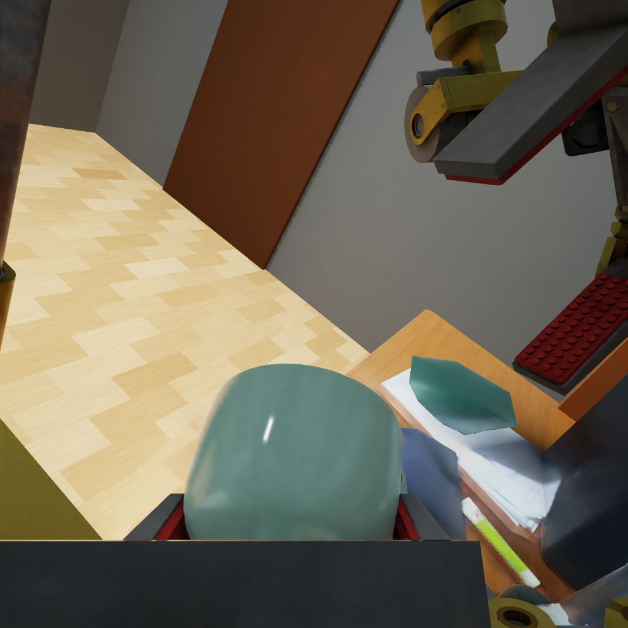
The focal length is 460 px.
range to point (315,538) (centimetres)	11
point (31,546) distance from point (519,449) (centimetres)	76
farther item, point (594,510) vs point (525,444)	point (525,444)
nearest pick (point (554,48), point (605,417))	point (554,48)
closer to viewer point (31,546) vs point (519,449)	point (31,546)
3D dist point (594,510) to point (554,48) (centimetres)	51
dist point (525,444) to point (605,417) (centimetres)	13
